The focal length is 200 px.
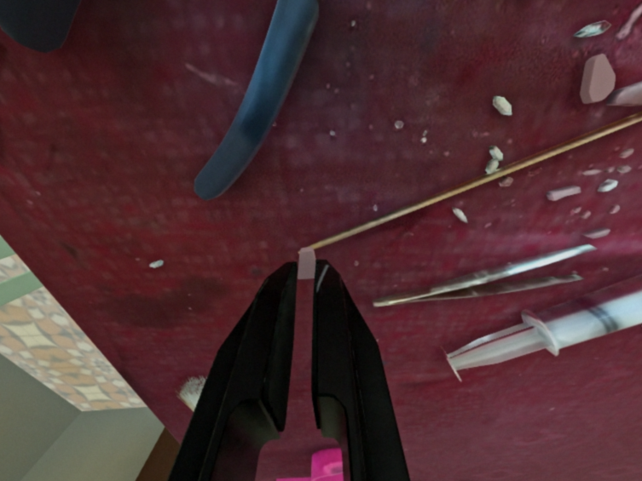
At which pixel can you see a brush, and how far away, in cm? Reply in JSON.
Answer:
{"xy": [188, 392], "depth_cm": 16.9}

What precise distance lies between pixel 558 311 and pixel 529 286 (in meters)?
0.033

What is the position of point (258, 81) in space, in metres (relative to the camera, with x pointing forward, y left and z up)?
(0.070, 0.023, 0.057)

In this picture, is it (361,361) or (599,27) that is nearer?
(361,361)

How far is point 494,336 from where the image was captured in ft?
0.481

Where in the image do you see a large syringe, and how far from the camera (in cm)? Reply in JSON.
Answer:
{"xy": [633, 292], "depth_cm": 11.6}

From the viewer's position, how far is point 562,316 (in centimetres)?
12.6

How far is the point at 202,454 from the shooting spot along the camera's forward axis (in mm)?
35

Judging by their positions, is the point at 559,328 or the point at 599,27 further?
the point at 559,328

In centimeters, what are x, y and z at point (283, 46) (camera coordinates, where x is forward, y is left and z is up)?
(6.6, 1.3, 6.6)

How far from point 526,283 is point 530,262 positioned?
1.6 cm

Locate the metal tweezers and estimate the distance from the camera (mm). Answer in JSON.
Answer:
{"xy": [486, 275], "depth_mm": 121}

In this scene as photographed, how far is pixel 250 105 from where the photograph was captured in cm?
7.3

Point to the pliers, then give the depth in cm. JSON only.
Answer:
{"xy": [219, 178], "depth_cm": 8.5}

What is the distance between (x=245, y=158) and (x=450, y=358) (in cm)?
18.8

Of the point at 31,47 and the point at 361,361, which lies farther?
the point at 31,47

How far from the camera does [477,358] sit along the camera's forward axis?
14.2 cm

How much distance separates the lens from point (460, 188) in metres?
0.098

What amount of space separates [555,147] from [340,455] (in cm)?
35.6

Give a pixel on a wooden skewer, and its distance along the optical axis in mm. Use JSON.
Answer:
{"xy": [621, 125], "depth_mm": 86}

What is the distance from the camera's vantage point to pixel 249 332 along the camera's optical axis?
0.155 feet

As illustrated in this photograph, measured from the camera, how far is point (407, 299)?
0.422ft
